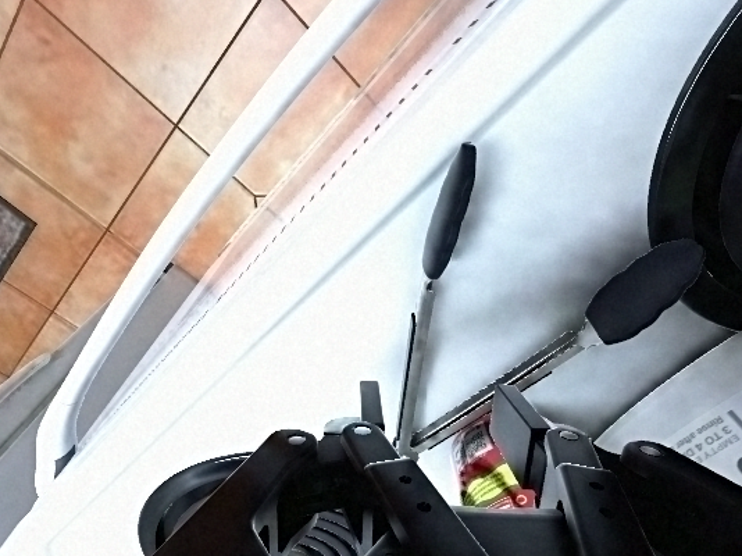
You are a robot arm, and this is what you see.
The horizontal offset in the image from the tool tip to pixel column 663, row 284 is 4 inches to the right.
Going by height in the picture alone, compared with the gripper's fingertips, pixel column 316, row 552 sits lower.
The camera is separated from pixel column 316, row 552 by 14 inches.
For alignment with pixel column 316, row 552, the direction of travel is left.
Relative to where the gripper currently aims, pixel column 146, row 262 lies 7 inches to the left and 2 inches up.
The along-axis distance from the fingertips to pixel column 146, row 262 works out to 5 inches.
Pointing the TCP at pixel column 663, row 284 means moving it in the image up.
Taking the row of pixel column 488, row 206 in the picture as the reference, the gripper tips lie below it.
